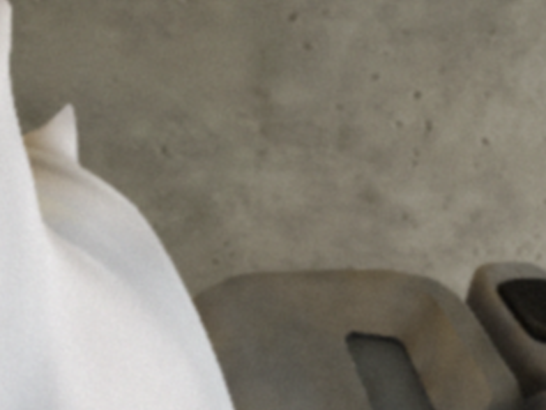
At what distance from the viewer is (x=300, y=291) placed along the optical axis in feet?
0.967

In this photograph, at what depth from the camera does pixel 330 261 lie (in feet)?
3.296

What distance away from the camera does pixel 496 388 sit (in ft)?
0.839

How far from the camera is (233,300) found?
29.1cm

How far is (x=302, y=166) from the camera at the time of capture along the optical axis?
0.998 m

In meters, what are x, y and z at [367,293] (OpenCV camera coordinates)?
(0.026, 0.025, 0.294)

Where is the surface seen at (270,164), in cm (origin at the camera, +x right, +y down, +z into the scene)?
(-0.3, -3.8, 99.1)

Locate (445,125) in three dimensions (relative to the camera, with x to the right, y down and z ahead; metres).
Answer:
(0.164, -0.076, 1.026)

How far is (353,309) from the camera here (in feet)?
0.956

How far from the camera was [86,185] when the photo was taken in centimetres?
15.7

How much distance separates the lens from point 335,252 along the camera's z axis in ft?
3.299

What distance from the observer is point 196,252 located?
97.8 cm
